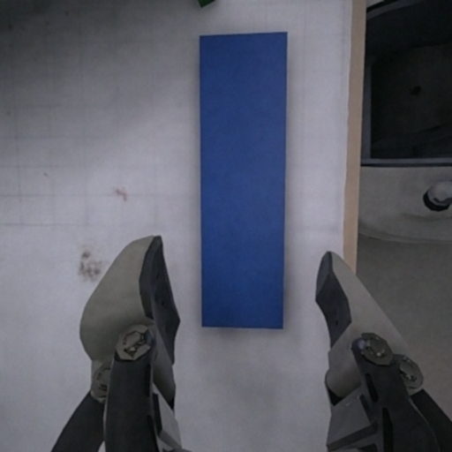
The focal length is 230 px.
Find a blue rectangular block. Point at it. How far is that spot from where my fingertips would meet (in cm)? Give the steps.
Where the fingertips would meet: at (245, 250), depth ≈ 11.5 cm
Blue rectangular block: at (233, 221), depth ≈ 13.7 cm
Ahead = object depth − fingertip depth = 13.7 − 11.5 = 2.2 cm
Right of the fingertips ≈ -0.5 cm
Down from the fingertips ≈ -1.5 cm
Total distance = √(ahead² + right² + down²) = √(2.2² + (-0.5)² + (-1.5)²) = 2.7 cm
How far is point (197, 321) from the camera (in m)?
0.16
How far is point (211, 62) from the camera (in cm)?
13.2
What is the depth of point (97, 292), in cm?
6.5
